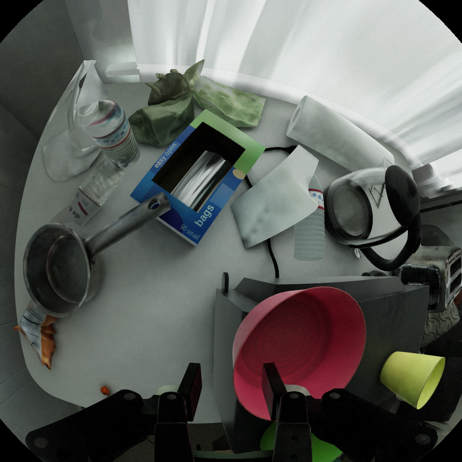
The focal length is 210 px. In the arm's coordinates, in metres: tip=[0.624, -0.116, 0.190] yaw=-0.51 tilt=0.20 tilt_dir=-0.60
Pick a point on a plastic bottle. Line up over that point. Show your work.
Plastic bottle: at (314, 229)
Going straight down, the gripper lands at: (203, 298)
Gap right in the picture ≈ 0.194 m
Gap up in the picture ≈ 0.123 m
Picture right, in the arm's axes = (cos(yaw), sin(yaw)) = (cos(-0.51), sin(-0.51)) = (0.873, -0.488)
Picture up, in the arm's axes = (-sin(yaw), cos(yaw)) = (0.488, 0.873)
Move = gap right · picture right + gap up · picture up = 0.194 · (0.873, -0.488) + 0.123 · (0.488, 0.873) = (0.229, 0.013) m
Goal = tip + move = (0.624, -0.116) + (0.229, 0.013) = (0.853, -0.103) m
Distance to move = √(0.229² + 0.013²) = 0.229 m
Already lined up (within 0.02 m)? 0.229 ≥ 0.02, so no
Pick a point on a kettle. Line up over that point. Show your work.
Kettle: at (376, 201)
Going straight down, the gripper lands at: (203, 298)
Gap right in the picture ≈ 0.265 m
Gap up in the picture ≈ 0.161 m
Picture right, in the arm's axes = (cos(yaw), sin(yaw)) = (cos(-0.51), sin(-0.51)) = (0.873, -0.488)
Picture up, in the arm's axes = (-sin(yaw), cos(yaw)) = (0.488, 0.873)
Move = gap right · picture right + gap up · picture up = 0.265 · (0.873, -0.488) + 0.161 · (0.488, 0.873) = (0.310, 0.011) m
Goal = tip + move = (0.624, -0.116) + (0.310, 0.011) = (0.934, -0.105) m
Distance to move = √(0.310² + 0.011²) = 0.310 m
Already lined up (within 0.02 m)? 0.310 ≥ 0.02, so no
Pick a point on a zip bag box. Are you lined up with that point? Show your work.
Zip bag box: at (197, 154)
Going straight down, the gripper lands at: (203, 298)
Gap right in the picture ≈ -0.016 m
Gap up in the picture ≈ 0.275 m
Picture right, in the arm's axes = (cos(yaw), sin(yaw)) = (cos(-0.51), sin(-0.51)) = (0.873, -0.488)
Picture up, in the arm's axes = (-sin(yaw), cos(yaw)) = (0.488, 0.873)
Move = gap right · picture right + gap up · picture up = -0.016 · (0.873, -0.488) + 0.275 · (0.488, 0.873) = (0.120, 0.248) m
Goal = tip + move = (0.624, -0.116) + (0.120, 0.248) = (0.744, 0.132) m
Distance to move = √(0.120² + 0.248²) = 0.276 m
Lined up (within 0.02 m)? 0.276 ≥ 0.02, so no
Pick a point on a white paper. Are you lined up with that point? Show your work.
White paper: at (274, 198)
Going straight down, the gripper lands at: (203, 298)
Gap right in the picture ≈ 0.124 m
Gap up in the picture ≈ 0.183 m
Picture right, in the arm's axes = (cos(yaw), sin(yaw)) = (cos(-0.51), sin(-0.51)) = (0.873, -0.488)
Picture up, in the arm's axes = (-sin(yaw), cos(yaw)) = (0.488, 0.873)
Move = gap right · picture right + gap up · picture up = 0.124 · (0.873, -0.488) + 0.183 · (0.488, 0.873) = (0.198, 0.099) m
Goal = tip + move = (0.624, -0.116) + (0.198, 0.099) = (0.822, -0.017) m
Distance to move = √(0.198² + 0.099²) = 0.221 m
Lined up (within 0.02 m)? 0.221 ≥ 0.02, so no
